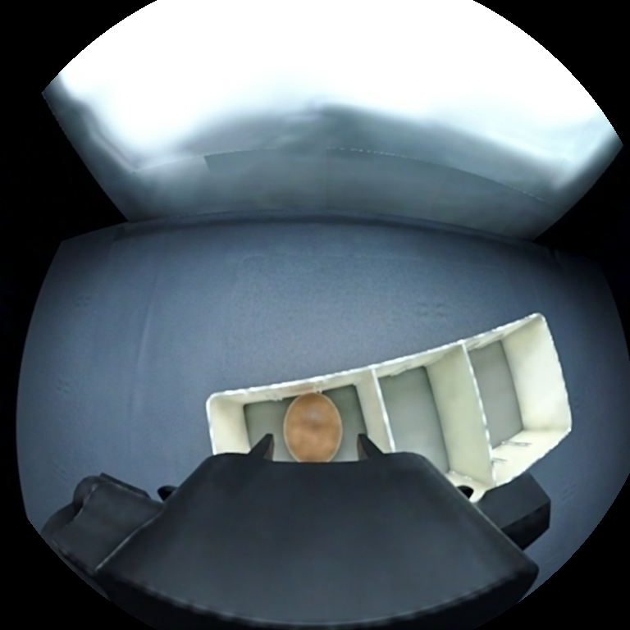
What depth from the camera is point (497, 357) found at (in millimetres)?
208

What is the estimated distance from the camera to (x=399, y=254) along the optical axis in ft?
0.849

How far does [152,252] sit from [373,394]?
315mm

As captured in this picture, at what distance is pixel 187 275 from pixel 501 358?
14.42 inches

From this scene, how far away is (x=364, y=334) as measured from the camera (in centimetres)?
22.4

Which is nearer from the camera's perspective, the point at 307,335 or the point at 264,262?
the point at 307,335

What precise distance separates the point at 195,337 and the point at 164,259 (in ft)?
0.406

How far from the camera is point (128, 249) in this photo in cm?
27.5

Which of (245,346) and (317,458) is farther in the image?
(245,346)

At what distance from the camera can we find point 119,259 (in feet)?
0.882

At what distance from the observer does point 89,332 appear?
22.6 centimetres

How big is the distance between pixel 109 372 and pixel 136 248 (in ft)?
0.578

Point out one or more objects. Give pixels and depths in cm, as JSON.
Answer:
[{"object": "divider", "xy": [459, 390], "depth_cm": 15.5}]

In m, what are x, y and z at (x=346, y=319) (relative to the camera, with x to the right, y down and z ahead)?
(0.030, 0.004, 0.230)

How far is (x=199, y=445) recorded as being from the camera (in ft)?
0.603

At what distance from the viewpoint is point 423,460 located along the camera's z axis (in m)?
0.033

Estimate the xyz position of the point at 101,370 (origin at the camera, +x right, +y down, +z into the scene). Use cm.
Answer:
(-25.8, 6.7, 20.8)

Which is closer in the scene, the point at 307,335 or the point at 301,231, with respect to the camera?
the point at 307,335
